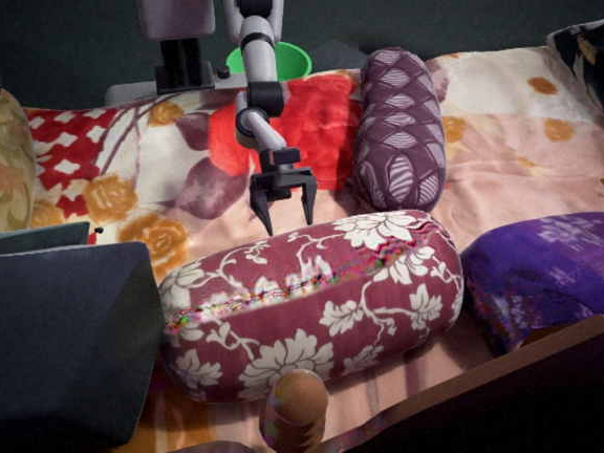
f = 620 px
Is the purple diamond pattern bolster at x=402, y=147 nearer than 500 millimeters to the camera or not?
No.
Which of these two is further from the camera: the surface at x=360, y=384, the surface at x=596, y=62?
The surface at x=596, y=62.
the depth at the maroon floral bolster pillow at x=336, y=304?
867 millimeters.
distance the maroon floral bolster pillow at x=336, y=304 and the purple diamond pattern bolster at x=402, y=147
418 millimeters.
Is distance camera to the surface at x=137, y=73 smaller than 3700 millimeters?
Yes.
